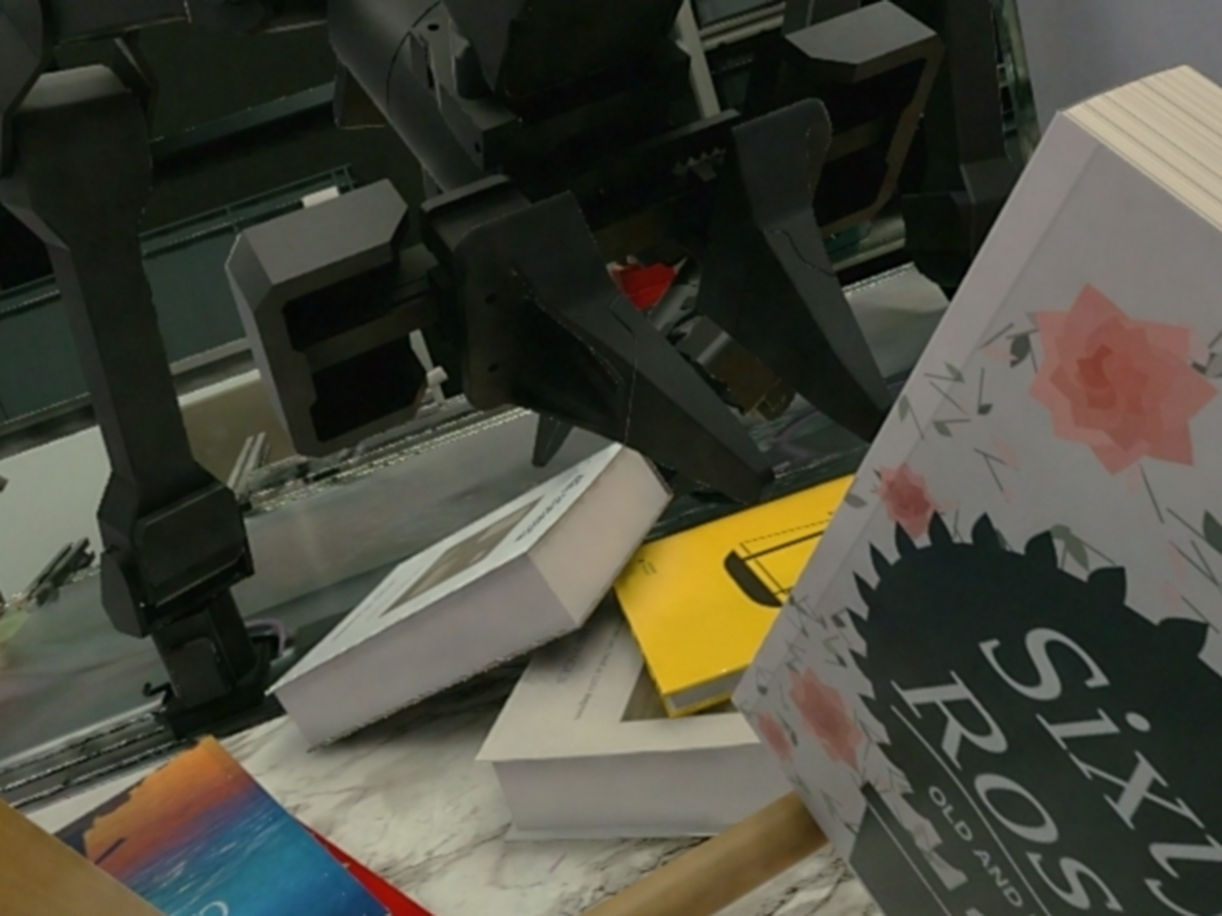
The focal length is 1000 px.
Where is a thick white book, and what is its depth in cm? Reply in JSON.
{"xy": [582, 541], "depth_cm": 49.4}
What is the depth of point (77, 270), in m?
0.53
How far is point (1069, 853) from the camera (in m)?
0.17
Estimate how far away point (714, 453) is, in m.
0.20
